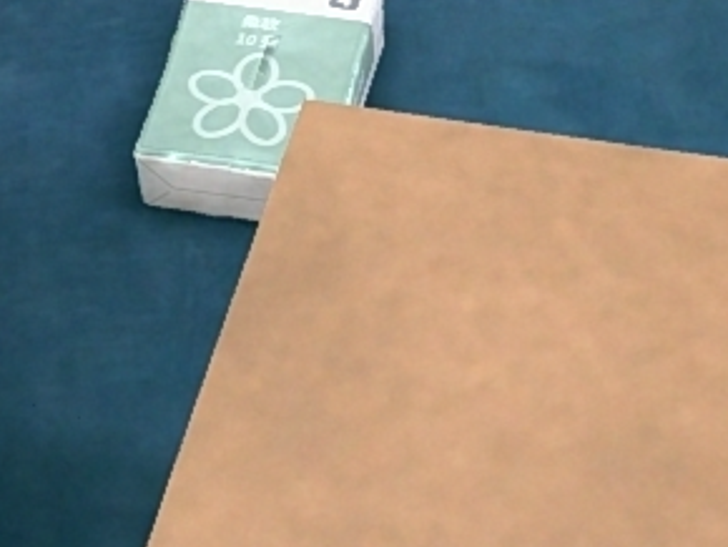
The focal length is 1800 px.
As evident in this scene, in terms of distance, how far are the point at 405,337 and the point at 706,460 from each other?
0.161ft

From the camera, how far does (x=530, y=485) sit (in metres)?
0.27

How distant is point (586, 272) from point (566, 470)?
0.119 ft

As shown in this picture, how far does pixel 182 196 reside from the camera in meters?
0.48

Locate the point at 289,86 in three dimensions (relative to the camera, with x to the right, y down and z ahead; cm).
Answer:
(-2.0, -5.0, 48.2)

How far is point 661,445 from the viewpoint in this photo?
273 mm

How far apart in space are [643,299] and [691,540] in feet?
0.14

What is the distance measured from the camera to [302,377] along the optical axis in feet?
0.92

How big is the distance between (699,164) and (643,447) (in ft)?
0.19

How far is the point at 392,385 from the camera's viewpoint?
27.9 cm

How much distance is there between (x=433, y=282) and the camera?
290 millimetres

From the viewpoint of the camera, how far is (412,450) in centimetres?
27.2

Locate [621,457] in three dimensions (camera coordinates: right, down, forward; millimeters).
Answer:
(38, 27, 271)

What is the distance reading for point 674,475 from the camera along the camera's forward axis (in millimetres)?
270

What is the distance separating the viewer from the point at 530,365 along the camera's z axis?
0.28 m

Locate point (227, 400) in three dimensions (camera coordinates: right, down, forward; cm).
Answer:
(-2.1, 2.0, 27.9)

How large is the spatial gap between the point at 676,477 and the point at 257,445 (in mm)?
62
